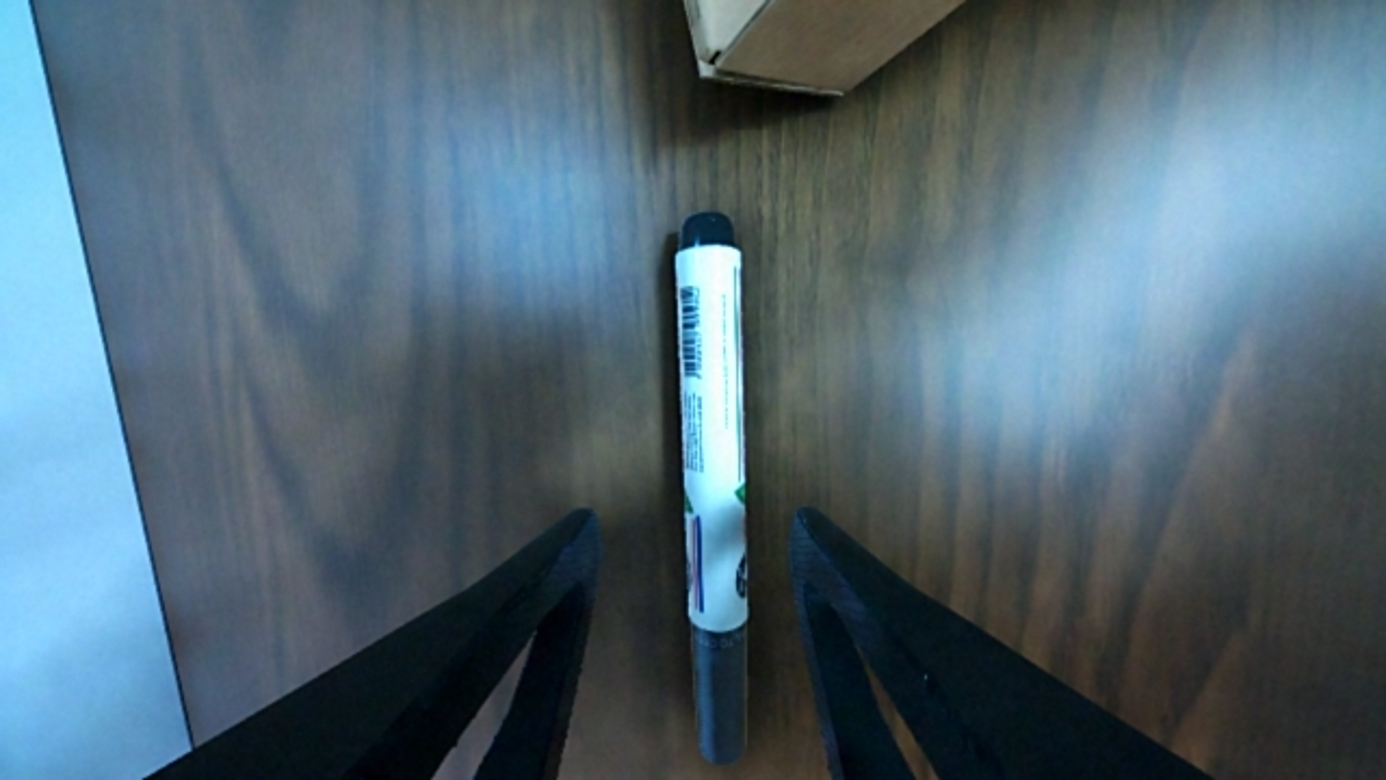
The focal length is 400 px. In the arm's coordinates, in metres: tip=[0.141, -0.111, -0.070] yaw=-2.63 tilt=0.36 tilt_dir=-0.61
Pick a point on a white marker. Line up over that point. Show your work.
White marker: pixel (707, 306)
Spot straight below the gripper: (700, 516)
Error right in the image ~ 0.002 m
Error up in the image ~ 0.051 m
Image right, in the arm's axes = (cos(yaw), sin(yaw)) = (cos(-2.63), sin(-2.63)) = (-0.872, -0.490)
Image up, in the arm's axes = (-sin(yaw), cos(yaw)) = (0.490, -0.872)
Move = error right * image right + error up * image up = 0.002 * (-0.872, -0.490) + 0.051 * (0.490, -0.872) = (0.023, -0.045) m
Target = tip + move = (0.141, -0.111) + (0.023, -0.045) = (0.164, -0.156) m
Length of the move = sqrt(0.023**2 + (-0.045)**2) = 0.051 m
Lined up before moving (within 0.02 m)? 0.051 >= 0.02, so no
